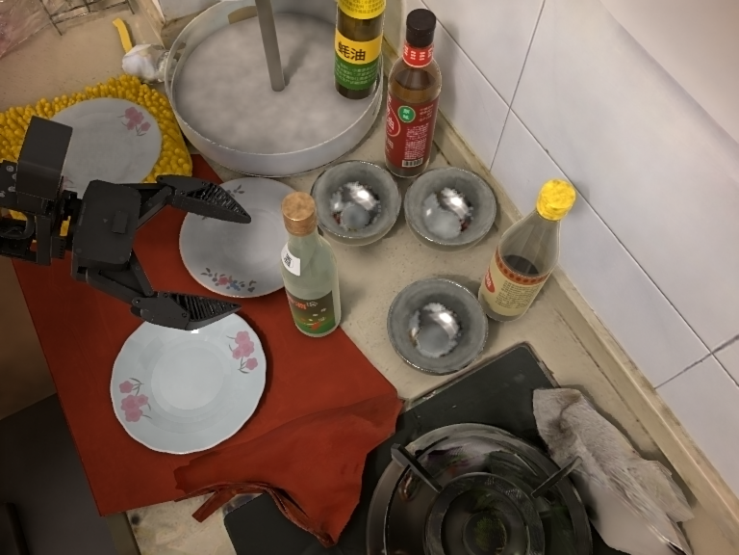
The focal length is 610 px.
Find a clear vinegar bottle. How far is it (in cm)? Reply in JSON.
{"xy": [522, 258], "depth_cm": 60.3}
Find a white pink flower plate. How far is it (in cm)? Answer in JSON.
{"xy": [212, 394], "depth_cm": 69.2}
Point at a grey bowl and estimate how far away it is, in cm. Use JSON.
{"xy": [448, 216], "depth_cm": 79.5}
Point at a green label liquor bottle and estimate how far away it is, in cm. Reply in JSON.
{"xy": [321, 316], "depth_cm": 66.5}
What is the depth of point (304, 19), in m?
0.923
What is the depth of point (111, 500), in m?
0.647
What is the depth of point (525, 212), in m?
0.744
